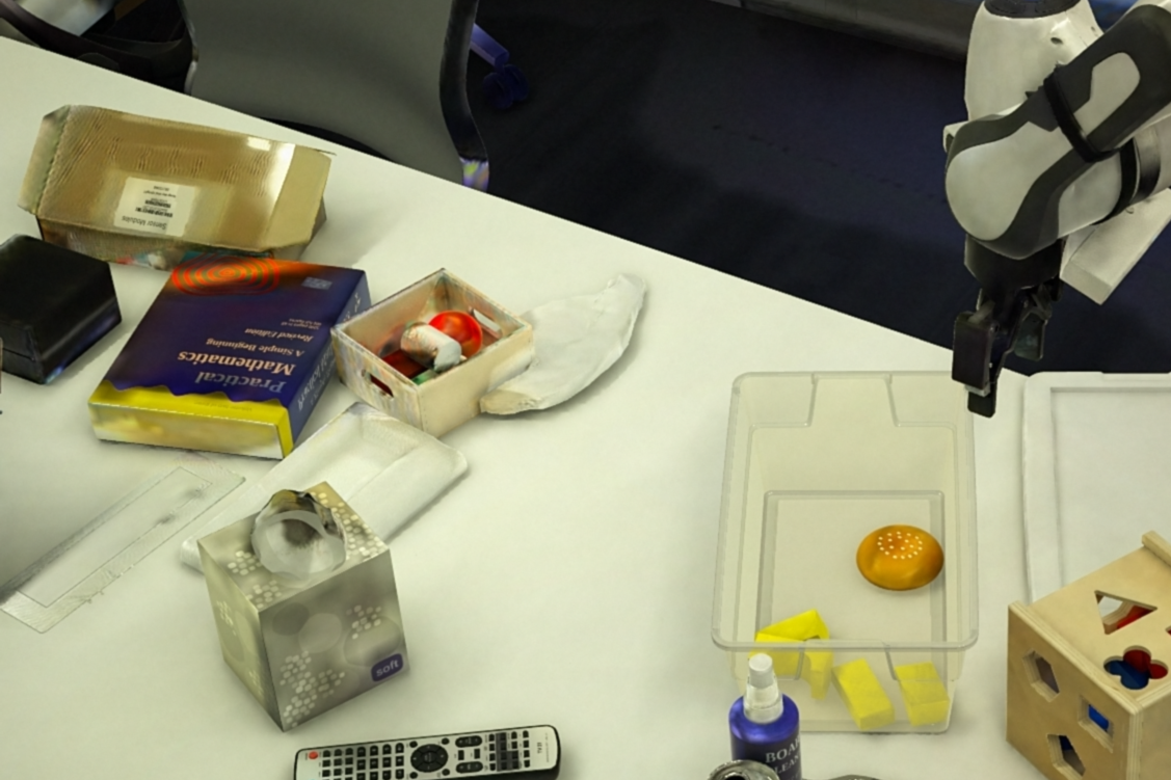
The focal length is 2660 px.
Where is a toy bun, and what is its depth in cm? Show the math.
Location: (908, 569)
Edge pixels: (856, 557), (944, 557)
Span in the image = 944 − 856 = 88 px
Physical span ≈ 7.2 cm
Depth = focal length × physical span / span in the image = 2660 × 7.2 / 88 = 217.6 cm
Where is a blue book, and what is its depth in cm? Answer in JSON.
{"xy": [256, 383], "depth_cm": 238.3}
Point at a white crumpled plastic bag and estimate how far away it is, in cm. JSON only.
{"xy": [591, 343], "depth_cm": 243.4}
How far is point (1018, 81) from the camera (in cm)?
186.8
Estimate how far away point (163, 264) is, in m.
2.605
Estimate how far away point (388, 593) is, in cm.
208.5
